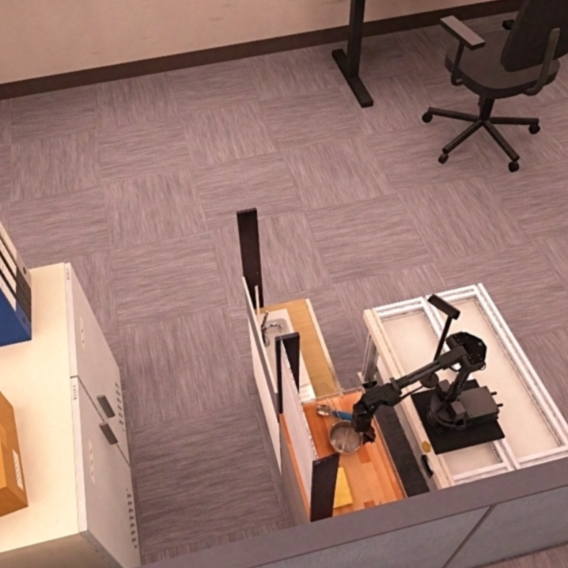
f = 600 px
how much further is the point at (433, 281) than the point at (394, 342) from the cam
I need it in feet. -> 2.6 ft more distance.
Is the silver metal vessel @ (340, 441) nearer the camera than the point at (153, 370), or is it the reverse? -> I'd say the silver metal vessel @ (340, 441).
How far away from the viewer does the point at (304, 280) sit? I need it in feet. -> Roughly 9.3 ft from the viewpoint.
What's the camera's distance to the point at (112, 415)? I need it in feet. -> Looks like 6.5 ft.
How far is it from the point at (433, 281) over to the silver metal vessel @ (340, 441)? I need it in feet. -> About 4.2 ft.
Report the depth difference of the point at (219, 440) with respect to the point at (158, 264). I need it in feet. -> Depth difference is -1.9 ft.
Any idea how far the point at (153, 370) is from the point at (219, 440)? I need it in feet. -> About 1.4 ft.
